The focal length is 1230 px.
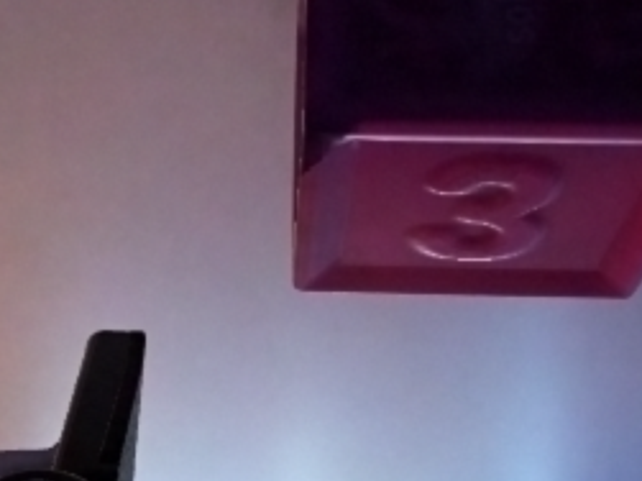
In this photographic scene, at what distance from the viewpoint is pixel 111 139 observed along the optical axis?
0.266m

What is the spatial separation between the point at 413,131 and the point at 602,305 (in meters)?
0.207

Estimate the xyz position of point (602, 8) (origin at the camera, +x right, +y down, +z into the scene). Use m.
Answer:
(0.037, -0.030, 0.166)

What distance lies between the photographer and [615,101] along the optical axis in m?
0.158

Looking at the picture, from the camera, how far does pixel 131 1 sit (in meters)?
0.220

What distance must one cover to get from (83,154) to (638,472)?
0.310m

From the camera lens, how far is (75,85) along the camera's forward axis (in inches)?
9.68

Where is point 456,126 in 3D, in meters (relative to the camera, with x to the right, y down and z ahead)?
(0.017, -0.014, 0.155)

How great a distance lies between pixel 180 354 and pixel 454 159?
0.773 feet

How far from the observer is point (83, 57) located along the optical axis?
0.237 m

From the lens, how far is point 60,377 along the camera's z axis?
1.347 feet

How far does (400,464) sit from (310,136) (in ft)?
1.180

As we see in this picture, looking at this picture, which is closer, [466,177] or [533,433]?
[466,177]

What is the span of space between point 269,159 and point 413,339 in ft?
0.384

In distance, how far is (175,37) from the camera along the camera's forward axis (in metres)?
0.231

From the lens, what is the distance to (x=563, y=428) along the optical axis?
0.454 meters

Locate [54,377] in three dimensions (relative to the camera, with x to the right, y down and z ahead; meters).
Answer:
(-0.089, 0.046, 0.411)

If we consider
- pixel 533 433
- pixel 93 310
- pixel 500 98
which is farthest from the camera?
pixel 533 433

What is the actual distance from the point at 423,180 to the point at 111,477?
0.230 feet

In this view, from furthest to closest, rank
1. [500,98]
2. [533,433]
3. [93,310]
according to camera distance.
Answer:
[533,433] → [93,310] → [500,98]

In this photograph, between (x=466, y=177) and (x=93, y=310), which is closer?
(x=466, y=177)

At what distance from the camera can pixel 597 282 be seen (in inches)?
7.90
